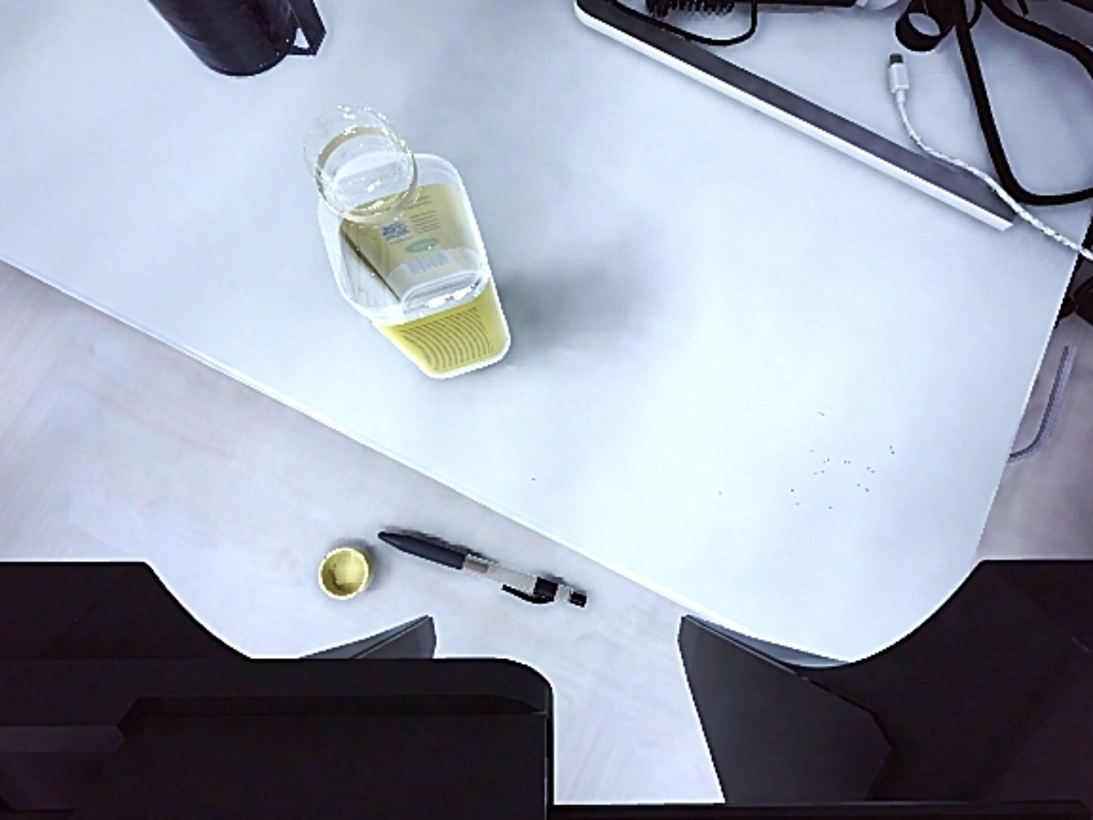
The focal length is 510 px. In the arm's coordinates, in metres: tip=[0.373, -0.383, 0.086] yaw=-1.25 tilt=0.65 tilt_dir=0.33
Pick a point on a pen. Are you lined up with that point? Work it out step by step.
Pen: pixel (452, 557)
Going straight down, the gripper lands at: (555, 553)
Offset right in the image ≈ -0.067 m
Offset up in the image ≈ -0.001 m
Image right, in the arm's axes = (cos(yaw), sin(yaw)) = (cos(-1.25), sin(-1.25)) = (0.315, -0.949)
Image up, in the arm's axes = (-sin(yaw), cos(yaw)) = (0.949, 0.315)
Move = offset right * image right + offset up * image up = -0.067 * (0.315, -0.949) + (-0.001) * (0.949, 0.315) = (-0.022, 0.063) m
Target = tip + move = (0.373, -0.383) + (-0.022, 0.063) = (0.351, -0.320) m
Length of the move = sqrt((-0.022)^2 + 0.063^2) = 0.067 m
Lined up (within 0.02 m)? 0.067 >= 0.02, so no
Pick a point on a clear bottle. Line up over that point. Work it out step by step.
Clear bottle: pixel (420, 205)
Going straight down, the gripper lands at: (555, 553)
Offset right in the image ≈ -0.044 m
Offset up in the image ≈ 0.131 m
Image right, in the arm's axes = (cos(yaw), sin(yaw)) = (cos(-1.25), sin(-1.25)) = (0.315, -0.949)
Image up, in the arm's axes = (-sin(yaw), cos(yaw)) = (0.949, 0.315)
Move = offset right * image right + offset up * image up = -0.044 * (0.315, -0.949) + 0.131 * (0.949, 0.315) = (0.110, 0.083) m
Target = tip + move = (0.373, -0.383) + (0.110, 0.083) = (0.483, -0.300) m
Length of the move = sqrt(0.110^2 + 0.083^2) = 0.138 m
Lined up before the move (within 0.02 m)? 0.138 >= 0.02, so no
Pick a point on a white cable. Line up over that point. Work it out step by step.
White cable: pixel (896, 88)
Going straight down, the gripper lands at: (555, 553)
Offset right in the image ≈ 0.219 m
Offset up in the image ≈ 0.297 m
Image right, in the arm's axes = (cos(yaw), sin(yaw)) = (cos(-1.25), sin(-1.25)) = (0.315, -0.949)
Image up, in the arm's axes = (-sin(yaw), cos(yaw)) = (0.949, 0.315)
Move = offset right * image right + offset up * image up = 0.219 * (0.315, -0.949) + 0.297 * (0.949, 0.315) = (0.351, -0.114) m
Target = tip + move = (0.373, -0.383) + (0.351, -0.114) = (0.724, -0.497) m
Length of the move = sqrt(0.351^2 + (-0.114)^2) = 0.369 m
Lined up before the move (within 0.02 m)? 0.369 >= 0.02, so no
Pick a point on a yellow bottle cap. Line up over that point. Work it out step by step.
Yellow bottle cap: pixel (340, 577)
Going straight down, the gripper lands at: (555, 553)
Offset right in the image ≈ -0.141 m
Offset up in the image ≈ -0.015 m
Image right, in the arm's axes = (cos(yaw), sin(yaw)) = (cos(-1.25), sin(-1.25)) = (0.315, -0.949)
Image up, in the arm's axes = (-sin(yaw), cos(yaw)) = (0.949, 0.315)
Move = offset right * image right + offset up * image up = -0.141 * (0.315, -0.949) + (-0.015) * (0.949, 0.315) = (-0.059, 0.129) m
Target = tip + move = (0.373, -0.383) + (-0.059, 0.129) = (0.314, -0.254) m
Length of the move = sqrt((-0.059)^2 + 0.129^2) = 0.142 m
Lined up before the move (within 0.02 m)? 0.142 >= 0.02, so no
